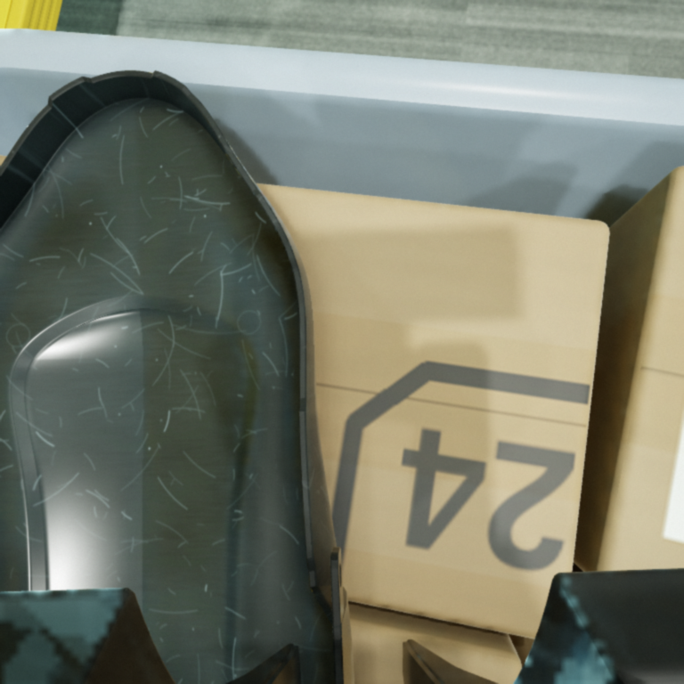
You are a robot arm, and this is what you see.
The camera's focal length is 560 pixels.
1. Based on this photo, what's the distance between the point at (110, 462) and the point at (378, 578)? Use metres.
roughly 0.099 metres
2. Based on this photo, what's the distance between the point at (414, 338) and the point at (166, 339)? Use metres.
roughly 0.087 metres
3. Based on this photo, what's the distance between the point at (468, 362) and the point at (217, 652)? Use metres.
roughly 0.124 metres
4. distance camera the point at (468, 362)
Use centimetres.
roughly 19.4 centimetres
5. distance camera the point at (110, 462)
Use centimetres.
roughly 19.3 centimetres
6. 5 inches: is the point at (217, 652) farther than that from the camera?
yes
